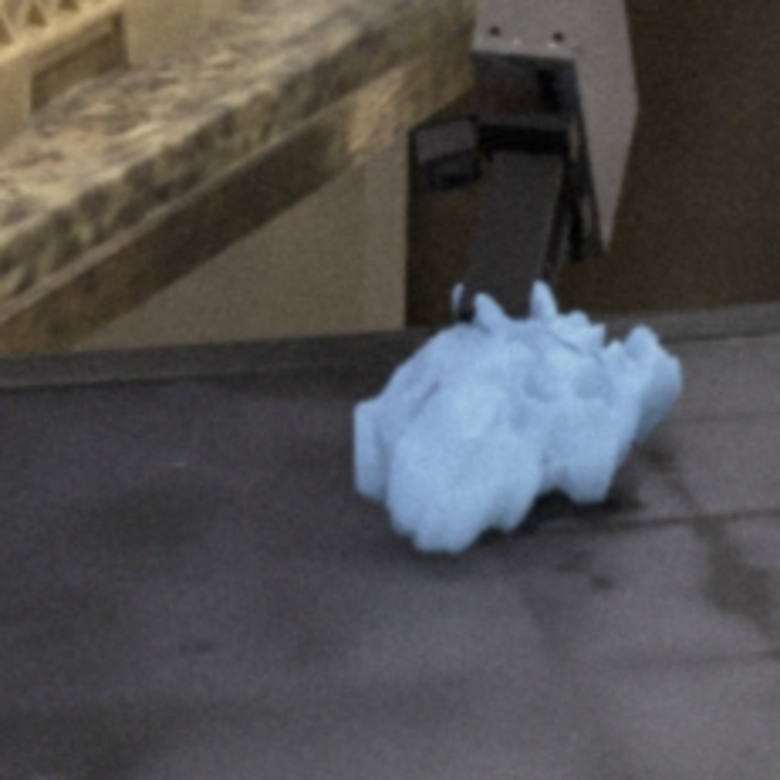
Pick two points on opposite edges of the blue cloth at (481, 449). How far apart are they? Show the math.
Real size ≈ 11.6 cm
Opposite edges: (394, 530), (603, 338)
Size in pixels = sqrt((603 - 394)^2 + (530 - 338)^2) = 284 px
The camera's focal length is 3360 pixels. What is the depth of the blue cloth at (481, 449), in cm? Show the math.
Depth = focal length * real size / size in pixels = 3360 * 11.6 / 284 = 137.2 cm
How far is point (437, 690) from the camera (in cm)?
118.8
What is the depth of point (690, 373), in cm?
147.6
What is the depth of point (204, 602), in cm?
124.9
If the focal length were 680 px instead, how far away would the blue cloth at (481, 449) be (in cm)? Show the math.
Depth = focal length * real size / size in pixels = 680 * 11.6 / 284 = 27.8 cm
